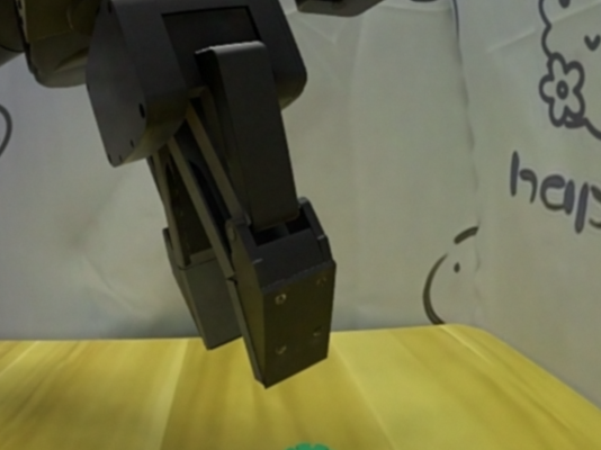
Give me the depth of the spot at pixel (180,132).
Somewhere near 13.2 cm.

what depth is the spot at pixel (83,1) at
Maybe 11.8 cm.

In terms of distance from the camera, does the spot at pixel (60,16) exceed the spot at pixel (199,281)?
No

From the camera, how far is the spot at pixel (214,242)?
It's roughly 12.9 cm from the lens.

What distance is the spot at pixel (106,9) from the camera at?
I'd say 10.5 cm.

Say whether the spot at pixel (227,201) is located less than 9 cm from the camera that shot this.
No

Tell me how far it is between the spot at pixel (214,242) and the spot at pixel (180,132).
Best guess: 3.8 cm.

